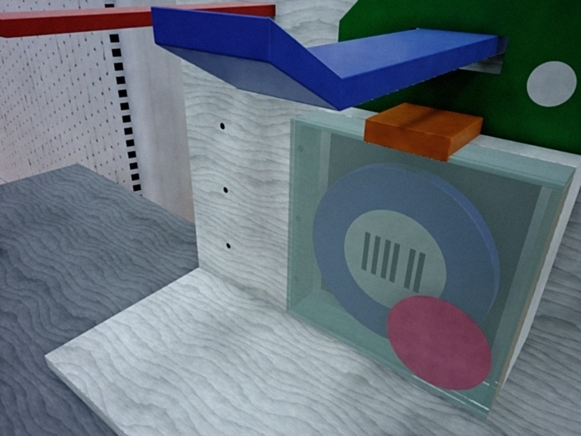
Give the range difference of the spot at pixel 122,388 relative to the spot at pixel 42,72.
Around -36.7 centimeters.
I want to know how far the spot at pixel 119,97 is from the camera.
Around 50.3 centimeters.
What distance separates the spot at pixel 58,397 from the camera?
Around 23.9 centimeters.
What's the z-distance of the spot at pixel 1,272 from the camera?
Around 33.5 centimeters.
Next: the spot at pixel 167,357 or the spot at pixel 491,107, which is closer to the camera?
The spot at pixel 491,107.
